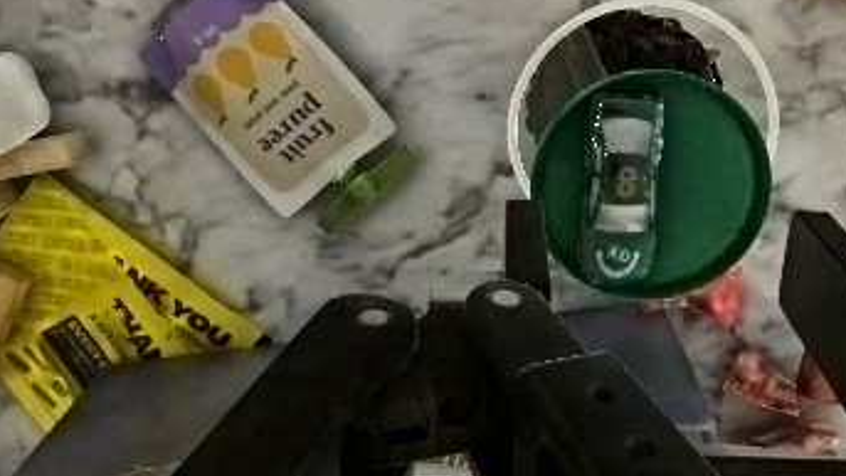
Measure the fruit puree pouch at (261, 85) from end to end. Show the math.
True size ≈ 11.1 cm
Opposite edges: (188, 4), (347, 179)
Apparent size = √((347 − 188)² + (179 − 4)²) = 236 px
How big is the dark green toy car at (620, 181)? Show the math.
True size ≈ 7.3 cm
Opposite edges: (613, 286), (627, 86)
Apparent size = √((627 − 613)² + (286 − 86)²) = 200 px
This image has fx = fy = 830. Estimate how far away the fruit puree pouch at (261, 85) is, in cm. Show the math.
Depth = focal length × true size / apparent size = 830 × 11.1 / 236 = 39.0 cm
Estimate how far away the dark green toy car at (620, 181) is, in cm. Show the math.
Depth = focal length × true size / apparent size = 830 × 7.3 / 200 = 30.3 cm
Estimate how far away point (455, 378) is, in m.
0.113
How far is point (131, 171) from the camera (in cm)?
43.0
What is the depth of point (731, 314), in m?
0.435
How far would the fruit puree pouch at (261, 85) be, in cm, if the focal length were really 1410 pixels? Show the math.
Depth = focal length × true size / apparent size = 1410 × 11.1 / 236 = 66.3 cm
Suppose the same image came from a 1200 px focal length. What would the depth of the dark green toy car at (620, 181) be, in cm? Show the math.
Depth = focal length × true size / apparent size = 1200 × 7.3 / 200 = 43.8 cm
